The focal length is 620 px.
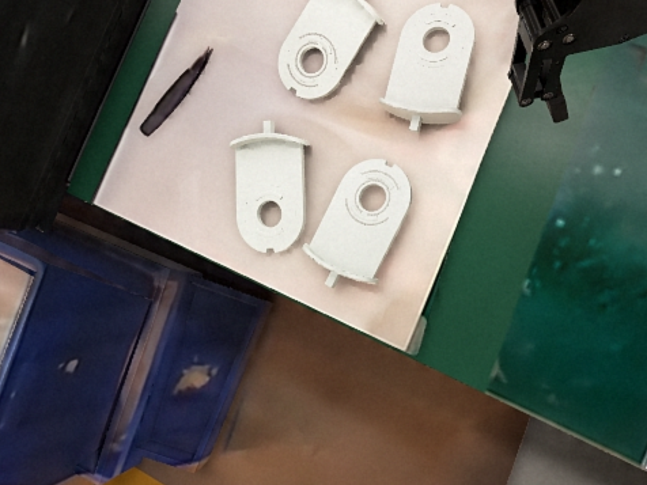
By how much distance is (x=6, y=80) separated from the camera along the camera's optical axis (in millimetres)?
475

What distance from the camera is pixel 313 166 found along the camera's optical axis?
465 millimetres

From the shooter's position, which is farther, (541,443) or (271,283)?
(541,443)

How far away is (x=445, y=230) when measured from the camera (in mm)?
419

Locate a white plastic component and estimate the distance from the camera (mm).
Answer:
(325,22), 459 mm

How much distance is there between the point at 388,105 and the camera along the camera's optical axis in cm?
42.2

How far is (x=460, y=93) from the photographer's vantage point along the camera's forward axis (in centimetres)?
41.0

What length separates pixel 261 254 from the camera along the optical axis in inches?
18.81

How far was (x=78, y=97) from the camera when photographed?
0.531 meters

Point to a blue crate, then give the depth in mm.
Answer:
[203,397], 1339 mm

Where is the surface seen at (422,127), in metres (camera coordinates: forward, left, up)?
(0.431, -0.071, 0.082)

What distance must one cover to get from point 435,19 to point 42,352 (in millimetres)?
850

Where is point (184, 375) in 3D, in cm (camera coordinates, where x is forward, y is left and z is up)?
(136.1, 27.1, -27.1)

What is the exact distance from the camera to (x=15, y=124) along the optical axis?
49.6 cm

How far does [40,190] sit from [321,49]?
0.252 m

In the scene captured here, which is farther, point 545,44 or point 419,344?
point 419,344

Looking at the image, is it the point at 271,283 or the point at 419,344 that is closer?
the point at 419,344

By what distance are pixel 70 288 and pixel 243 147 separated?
0.661 metres

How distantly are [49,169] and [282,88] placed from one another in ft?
0.650
